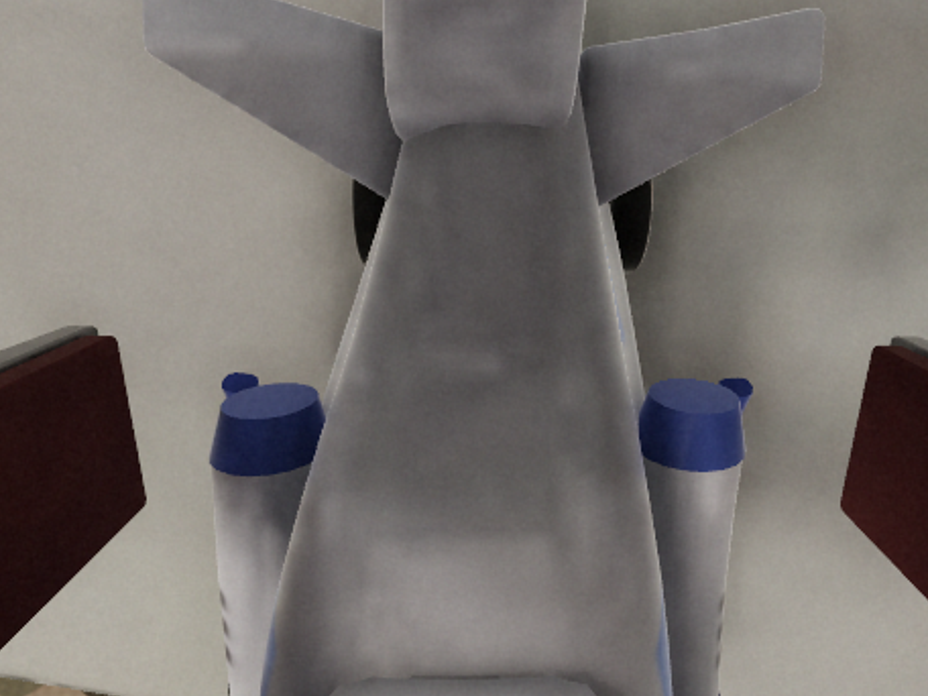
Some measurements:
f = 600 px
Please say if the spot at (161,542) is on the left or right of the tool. left
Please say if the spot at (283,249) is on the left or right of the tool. left
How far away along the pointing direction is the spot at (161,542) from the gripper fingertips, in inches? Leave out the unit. 2.3
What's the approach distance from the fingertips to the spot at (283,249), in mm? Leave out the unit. 58
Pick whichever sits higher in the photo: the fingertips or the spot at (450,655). the fingertips
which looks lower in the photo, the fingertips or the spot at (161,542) the spot at (161,542)
